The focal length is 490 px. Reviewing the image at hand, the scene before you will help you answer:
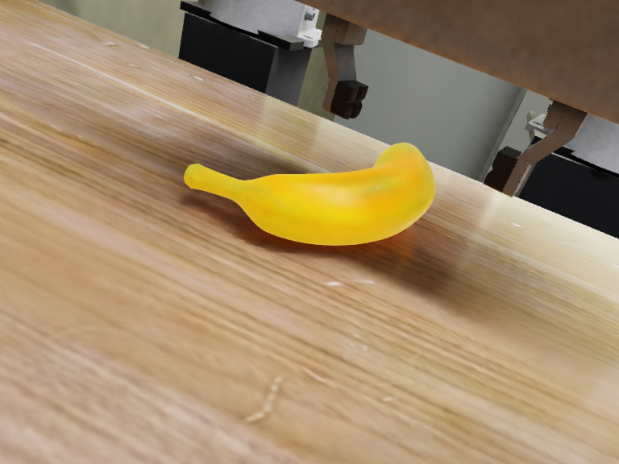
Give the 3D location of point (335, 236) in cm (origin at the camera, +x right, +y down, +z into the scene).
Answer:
(1.2, 0.2, 21.5)

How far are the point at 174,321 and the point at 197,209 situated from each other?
7.7cm

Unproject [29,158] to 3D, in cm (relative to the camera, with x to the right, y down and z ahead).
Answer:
(-12.5, -3.3, 22.2)

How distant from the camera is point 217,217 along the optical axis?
0.732 feet

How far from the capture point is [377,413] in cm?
14.9

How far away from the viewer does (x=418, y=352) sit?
180mm

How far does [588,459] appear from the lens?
15.7 centimetres

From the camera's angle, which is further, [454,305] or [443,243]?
[443,243]

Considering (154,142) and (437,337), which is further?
(154,142)

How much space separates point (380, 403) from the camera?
0.153 m

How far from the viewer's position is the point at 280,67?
0.683m

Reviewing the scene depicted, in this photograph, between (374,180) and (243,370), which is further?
(374,180)

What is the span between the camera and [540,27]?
0.608ft

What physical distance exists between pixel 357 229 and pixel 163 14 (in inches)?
49.72

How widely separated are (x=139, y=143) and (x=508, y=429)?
0.730ft

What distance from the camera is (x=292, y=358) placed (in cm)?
16.0

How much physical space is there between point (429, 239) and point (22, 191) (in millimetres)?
194
